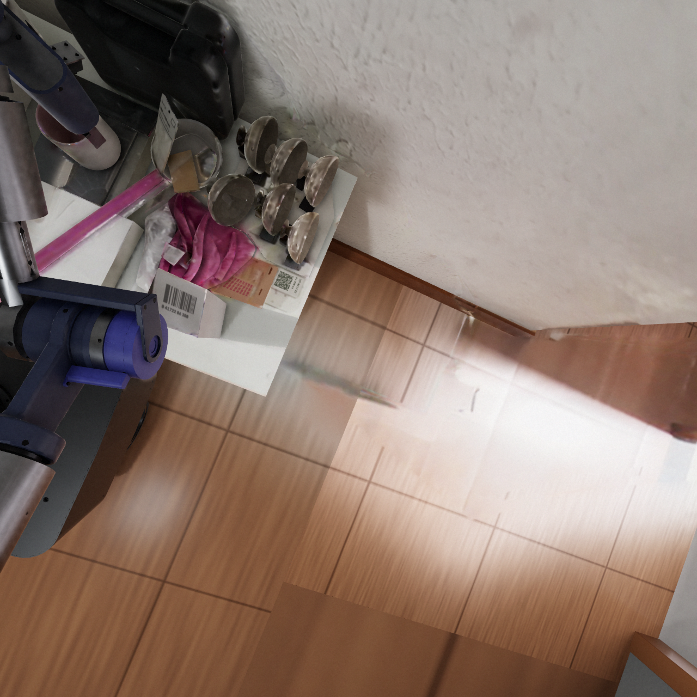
(1) camera to the orange card @ (255,282) distance pls
Give it in inches.
Solution: 31.1
(2) Checking: how far is point (191,227) from my camera right now, in inches?
Solution: 29.2
(3) Identify whichever of point (145,265) and point (103,354) lies farther from the camera.
Solution: point (145,265)
(4) Please tell me the depth of the smoky goblet @ (259,133) as seen from the camera. Give it in inches.
Solution: 26.8
(5) Camera-wise, the tan card @ (183,161) or point (5,85), which is closer?
Solution: point (5,85)
(6) Estimate depth: point (132,22). Give it in inches.
Solution: 22.8
(7) Which would the camera see as farther away: point (147,330) or point (218,306)?
Solution: point (218,306)
